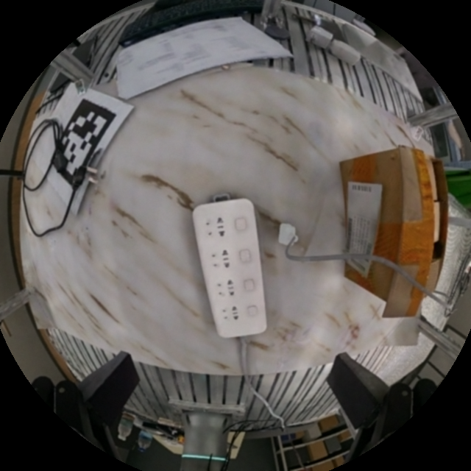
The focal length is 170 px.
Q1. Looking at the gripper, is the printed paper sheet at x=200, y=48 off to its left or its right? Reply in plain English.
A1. To grasp the printed paper sheet at x=200, y=48, the jaws have to slide left.

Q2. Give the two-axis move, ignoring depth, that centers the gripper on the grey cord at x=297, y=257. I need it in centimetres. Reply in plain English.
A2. The planar move that aligns the end effector with the grey cord at x=297, y=257 is 5.7 centimetres right and 4.3 centimetres up.

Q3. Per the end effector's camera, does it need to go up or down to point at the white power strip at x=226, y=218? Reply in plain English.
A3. In the gripper's camera frame, the direction toward the white power strip at x=226, y=218 is up.

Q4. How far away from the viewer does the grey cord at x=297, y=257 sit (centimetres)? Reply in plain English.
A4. The camera sees the grey cord at x=297, y=257 at a depth of 14.8 centimetres.

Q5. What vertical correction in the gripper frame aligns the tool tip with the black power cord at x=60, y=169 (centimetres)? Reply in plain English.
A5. The up/down offset of the black power cord at x=60, y=169 from the tool axis, in the end effector's frame, is 18.9 centimetres up.

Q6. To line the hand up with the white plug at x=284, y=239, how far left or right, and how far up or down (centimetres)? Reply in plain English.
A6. The planar move that aligns the end effector with the white plug at x=284, y=239 is 6.2 centimetres right and 5.6 centimetres up.

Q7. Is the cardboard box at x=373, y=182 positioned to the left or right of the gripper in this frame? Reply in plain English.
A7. With the gripper as reference, the cardboard box at x=373, y=182 sits to the right.

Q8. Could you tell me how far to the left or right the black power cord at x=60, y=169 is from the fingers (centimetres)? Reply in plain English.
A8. The lateral shift required before the jaws line up with the black power cord at x=60, y=169 is 34.0 centimetres left.

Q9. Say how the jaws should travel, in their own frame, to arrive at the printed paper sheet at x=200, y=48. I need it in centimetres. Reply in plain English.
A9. Using the gripper's own axes, the move from the fingertips to the printed paper sheet at x=200, y=48 is 6.4 centimetres left, 40.8 centimetres up and 11.9 centimetres forward.

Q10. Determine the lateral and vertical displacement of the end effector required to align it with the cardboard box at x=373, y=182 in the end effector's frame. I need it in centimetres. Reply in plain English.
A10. The sideways and vertical offset from the gripper's axis to the cardboard box at x=373, y=182 is 17.6 centimetres right and 12.9 centimetres up.

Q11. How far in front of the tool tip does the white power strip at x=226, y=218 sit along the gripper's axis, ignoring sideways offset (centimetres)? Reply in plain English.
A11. Projected onto the approach axis, the distance from the fingertips to the white power strip at x=226, y=218 comes to 13.9 centimetres.

